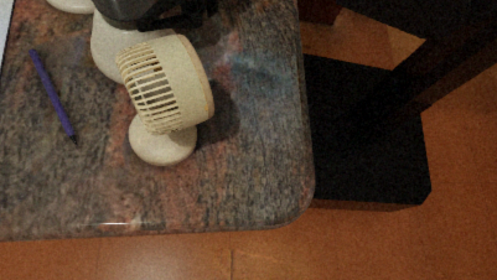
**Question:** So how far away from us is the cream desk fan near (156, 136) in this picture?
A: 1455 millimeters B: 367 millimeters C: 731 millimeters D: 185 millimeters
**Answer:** B

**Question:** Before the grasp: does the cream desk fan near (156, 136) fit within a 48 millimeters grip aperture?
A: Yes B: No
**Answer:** B

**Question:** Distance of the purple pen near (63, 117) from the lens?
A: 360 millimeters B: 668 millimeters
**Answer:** A

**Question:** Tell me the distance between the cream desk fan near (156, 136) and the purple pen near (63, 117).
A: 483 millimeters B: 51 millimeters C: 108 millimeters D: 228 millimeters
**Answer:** C

